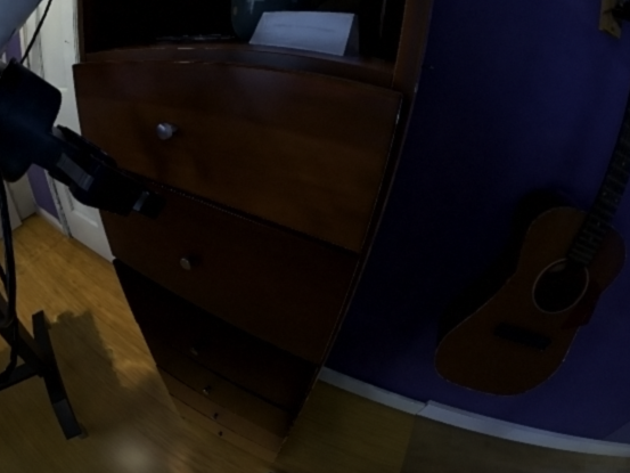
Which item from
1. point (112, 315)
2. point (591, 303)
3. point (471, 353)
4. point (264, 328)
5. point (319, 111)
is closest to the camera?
point (319, 111)

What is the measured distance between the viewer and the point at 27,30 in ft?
2.293

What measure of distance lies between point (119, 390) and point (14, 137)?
3.813 ft

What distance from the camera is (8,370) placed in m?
0.091

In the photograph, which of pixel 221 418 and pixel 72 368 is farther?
pixel 72 368

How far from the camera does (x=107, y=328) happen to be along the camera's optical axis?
1.080 m

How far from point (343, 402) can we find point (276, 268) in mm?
1006

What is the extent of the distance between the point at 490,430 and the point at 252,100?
141.7 cm

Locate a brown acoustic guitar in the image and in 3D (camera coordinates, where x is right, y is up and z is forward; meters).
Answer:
(579, 243), at (0.468, -0.015, 0.401)

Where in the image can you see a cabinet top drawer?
[202,145]

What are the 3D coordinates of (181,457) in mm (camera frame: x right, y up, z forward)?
(-415, -753, 772)

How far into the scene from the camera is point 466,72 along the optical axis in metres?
0.462

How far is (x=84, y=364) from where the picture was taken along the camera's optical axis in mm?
919

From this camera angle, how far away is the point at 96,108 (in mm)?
254

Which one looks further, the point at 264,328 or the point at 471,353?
the point at 471,353

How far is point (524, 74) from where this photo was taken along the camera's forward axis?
1.375 ft

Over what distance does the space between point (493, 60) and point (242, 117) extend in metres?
0.499

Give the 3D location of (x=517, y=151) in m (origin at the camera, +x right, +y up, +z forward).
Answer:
(0.406, 0.161, 0.500)

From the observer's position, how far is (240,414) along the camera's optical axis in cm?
55.9
